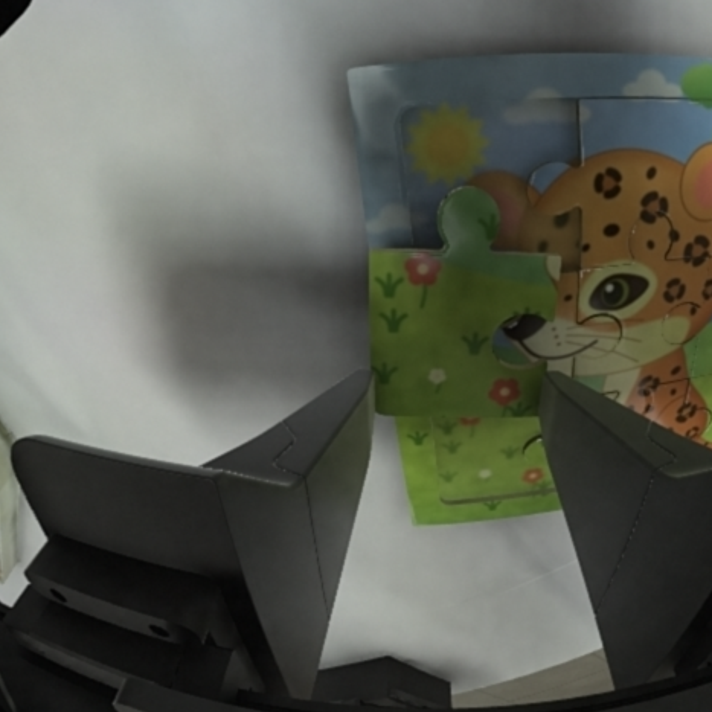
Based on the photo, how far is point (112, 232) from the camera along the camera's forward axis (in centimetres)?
12.4

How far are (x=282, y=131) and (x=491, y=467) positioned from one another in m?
0.12

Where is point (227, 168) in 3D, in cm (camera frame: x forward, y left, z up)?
(11.1, 3.3, 4.6)

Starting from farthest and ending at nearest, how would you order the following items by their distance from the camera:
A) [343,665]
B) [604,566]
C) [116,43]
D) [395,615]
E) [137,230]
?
[343,665] → [395,615] → [137,230] → [116,43] → [604,566]

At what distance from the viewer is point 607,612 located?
0.229 ft

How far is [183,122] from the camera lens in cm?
10.6

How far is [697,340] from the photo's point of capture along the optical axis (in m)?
0.12

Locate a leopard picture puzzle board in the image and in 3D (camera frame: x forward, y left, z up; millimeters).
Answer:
(423,125), at (98, -14, 51)

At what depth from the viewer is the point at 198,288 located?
13.0cm

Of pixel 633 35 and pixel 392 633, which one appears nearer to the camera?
pixel 633 35

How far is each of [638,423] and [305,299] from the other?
3.42 inches

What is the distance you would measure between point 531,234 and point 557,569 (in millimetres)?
151

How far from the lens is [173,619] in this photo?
1.65 inches

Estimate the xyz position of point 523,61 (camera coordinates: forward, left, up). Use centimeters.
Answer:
(8.5, -3.6, 6.3)

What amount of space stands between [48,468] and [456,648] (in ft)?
0.82

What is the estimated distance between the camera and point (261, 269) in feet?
0.41

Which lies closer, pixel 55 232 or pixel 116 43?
pixel 116 43

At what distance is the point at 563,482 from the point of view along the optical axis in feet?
0.30
